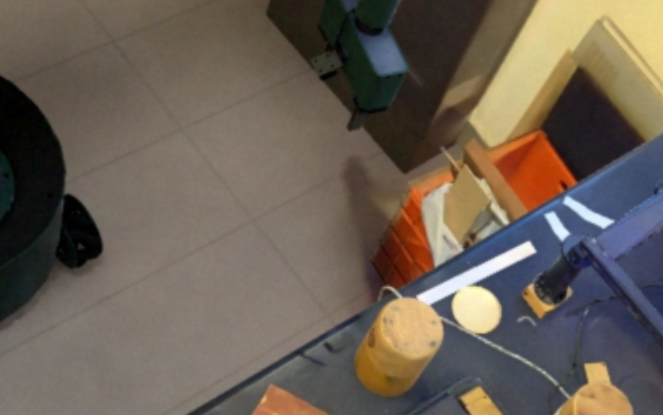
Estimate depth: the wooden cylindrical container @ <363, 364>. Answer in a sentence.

The distance from the camera to the wooden cylindrical container @ <363, 364> is 5.1 ft.

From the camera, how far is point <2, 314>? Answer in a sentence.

Point <2, 314> lies at roughly 7.6 ft from the camera.

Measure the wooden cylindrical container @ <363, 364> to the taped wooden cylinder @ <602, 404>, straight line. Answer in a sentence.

Taking depth into account, the wooden cylindrical container @ <363, 364> and the taped wooden cylinder @ <602, 404> are 1.0 ft apart.

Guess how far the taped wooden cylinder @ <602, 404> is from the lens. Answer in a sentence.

From the lens, the taped wooden cylinder @ <602, 404> is about 5.0 ft away.

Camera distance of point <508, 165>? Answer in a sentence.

The camera sees point <508, 165> at a depth of 8.5 ft.

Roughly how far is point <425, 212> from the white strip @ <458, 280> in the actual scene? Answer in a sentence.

From point <425, 212> to the white strip @ <458, 280> it is 2.1 ft.

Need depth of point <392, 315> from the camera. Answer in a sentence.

Point <392, 315> appears at a camera distance of 4.9 ft.

